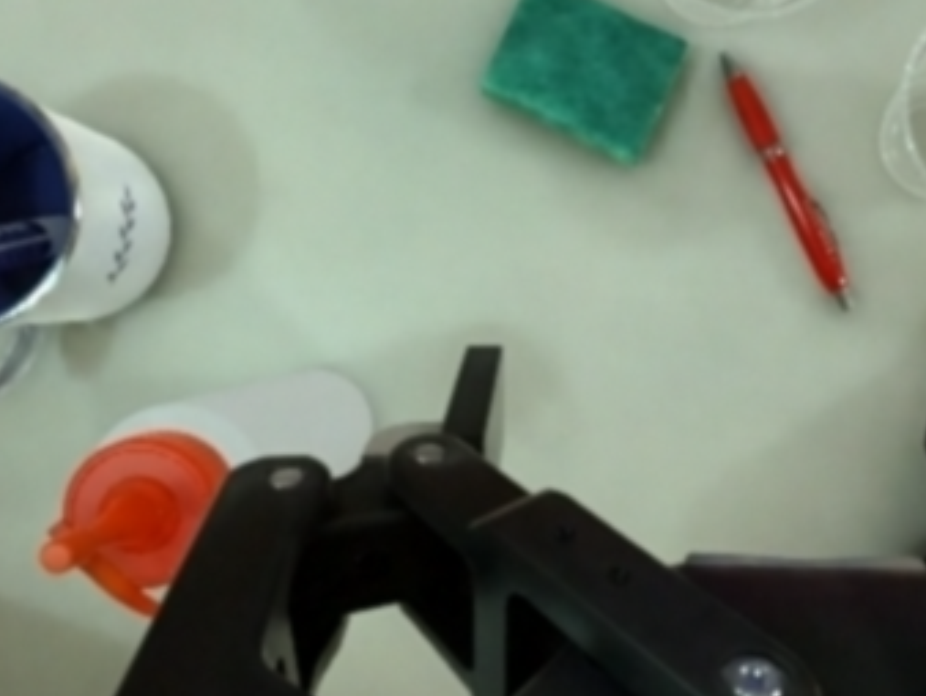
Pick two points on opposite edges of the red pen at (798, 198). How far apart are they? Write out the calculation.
Physical span ≈ 13.6 cm
Opposite edges: (724, 49), (851, 304)
Span in the image = √((851 − 724)² + (304 − 49)²) = 285 px
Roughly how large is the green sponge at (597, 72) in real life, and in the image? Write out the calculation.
Physical span ≈ 7.9 cm
Opposite edges: (506, 30), (664, 103)
Span in the image = √((664 − 506)² + (103 − 30)²) = 174 px
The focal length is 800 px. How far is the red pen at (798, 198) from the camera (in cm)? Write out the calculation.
Depth = focal length × physical span ÷ span in the image = 800 × 13.6 ÷ 285 = 38.2 cm
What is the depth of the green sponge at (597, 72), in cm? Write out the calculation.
Depth = focal length × physical span ÷ span in the image = 800 × 7.9 ÷ 174 = 36.3 cm
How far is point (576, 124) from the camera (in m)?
0.365
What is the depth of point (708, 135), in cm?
38.8
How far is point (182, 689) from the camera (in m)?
0.074
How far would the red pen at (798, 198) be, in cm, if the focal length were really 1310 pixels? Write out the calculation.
Depth = focal length × physical span ÷ span in the image = 1310 × 13.6 ÷ 285 = 62.5 cm
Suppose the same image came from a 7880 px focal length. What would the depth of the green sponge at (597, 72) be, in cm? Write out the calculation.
Depth = focal length × physical span ÷ span in the image = 7880 × 7.9 ÷ 174 = 357.8 cm
